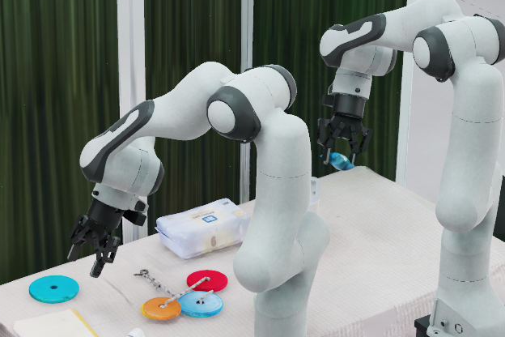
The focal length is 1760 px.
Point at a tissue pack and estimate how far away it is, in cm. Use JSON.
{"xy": [214, 224], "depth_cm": 430.0}
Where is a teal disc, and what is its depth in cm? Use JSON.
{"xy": [48, 292], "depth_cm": 412.0}
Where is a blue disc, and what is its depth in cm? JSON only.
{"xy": [188, 302], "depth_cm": 407.6}
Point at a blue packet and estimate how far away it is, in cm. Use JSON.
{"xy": [339, 158], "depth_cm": 417.3}
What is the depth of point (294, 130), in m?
3.470
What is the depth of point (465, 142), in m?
3.754
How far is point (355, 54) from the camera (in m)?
4.093
